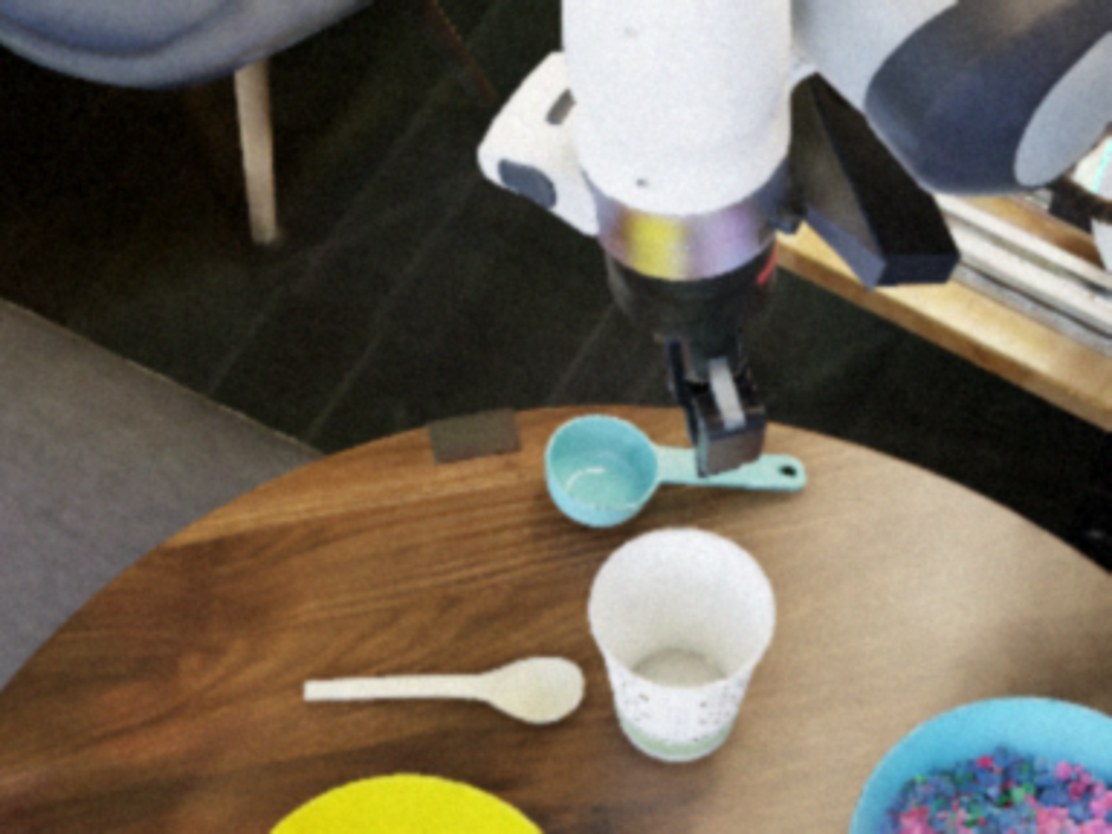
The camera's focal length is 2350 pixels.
**Question:** Is the width of the cup seen at (684, 655) above 0.04 m?
**Answer:** Yes

**Question:** I'd like the distance from the camera to the cup seen at (684, 655). In m, please. Tell me briefly.
**Answer:** Approximately 1.22 m.

